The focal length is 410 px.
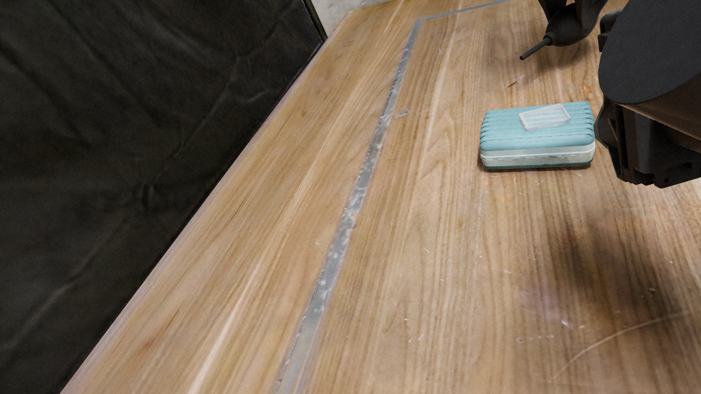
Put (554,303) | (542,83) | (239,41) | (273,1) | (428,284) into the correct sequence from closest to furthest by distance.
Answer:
(554,303)
(428,284)
(542,83)
(239,41)
(273,1)

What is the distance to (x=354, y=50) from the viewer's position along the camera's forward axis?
3.147ft

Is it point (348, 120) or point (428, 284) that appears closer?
point (428, 284)

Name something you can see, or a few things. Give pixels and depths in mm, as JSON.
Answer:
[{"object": "small translucent case", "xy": [539, 117], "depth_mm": 456}, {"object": "black air blower", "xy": [570, 33], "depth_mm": 557}, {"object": "teal case", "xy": [525, 147], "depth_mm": 452}]

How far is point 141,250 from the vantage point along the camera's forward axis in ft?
1.840

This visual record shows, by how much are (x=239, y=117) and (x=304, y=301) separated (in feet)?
1.526

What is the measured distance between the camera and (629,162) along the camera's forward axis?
9.25 inches

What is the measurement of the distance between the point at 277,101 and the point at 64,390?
2.140 feet

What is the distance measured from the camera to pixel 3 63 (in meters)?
0.423

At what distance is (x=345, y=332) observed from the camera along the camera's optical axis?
15.33 inches

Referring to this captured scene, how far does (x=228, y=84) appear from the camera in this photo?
776mm

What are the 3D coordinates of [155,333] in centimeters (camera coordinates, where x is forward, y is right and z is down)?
(46.8, -22.1, 15.5)

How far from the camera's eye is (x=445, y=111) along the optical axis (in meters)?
0.629

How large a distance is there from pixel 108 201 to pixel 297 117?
0.366 meters

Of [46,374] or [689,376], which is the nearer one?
[689,376]

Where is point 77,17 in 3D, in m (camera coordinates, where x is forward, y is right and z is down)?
(0.503, -0.333, -0.219)

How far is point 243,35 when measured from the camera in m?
0.860

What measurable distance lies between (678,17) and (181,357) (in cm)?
46.6
